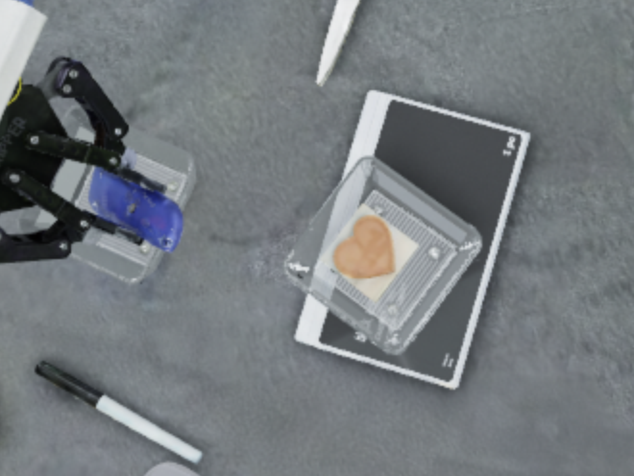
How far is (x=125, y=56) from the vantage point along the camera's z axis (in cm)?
101.3

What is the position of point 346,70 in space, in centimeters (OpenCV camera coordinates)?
(2.2, -12.6, 99.7)

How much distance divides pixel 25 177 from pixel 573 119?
16.16 inches

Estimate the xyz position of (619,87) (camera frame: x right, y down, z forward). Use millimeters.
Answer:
(222, -111, 978)

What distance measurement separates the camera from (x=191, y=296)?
0.995m

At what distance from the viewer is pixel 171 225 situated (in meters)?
0.821

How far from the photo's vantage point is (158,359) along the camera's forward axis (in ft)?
3.262

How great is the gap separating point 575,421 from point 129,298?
339 millimetres

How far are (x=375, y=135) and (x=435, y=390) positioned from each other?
0.191 m

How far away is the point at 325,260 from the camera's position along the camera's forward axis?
37.25 inches

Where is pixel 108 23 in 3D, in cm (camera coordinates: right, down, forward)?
(-16.0, -16.4, 101.5)

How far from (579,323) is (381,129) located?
0.201 m

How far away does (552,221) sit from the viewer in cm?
97.6

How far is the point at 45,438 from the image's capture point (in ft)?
3.268

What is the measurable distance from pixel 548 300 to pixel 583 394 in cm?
7.1

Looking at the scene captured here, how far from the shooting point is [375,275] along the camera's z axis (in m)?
0.939

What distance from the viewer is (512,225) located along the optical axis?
0.978 meters
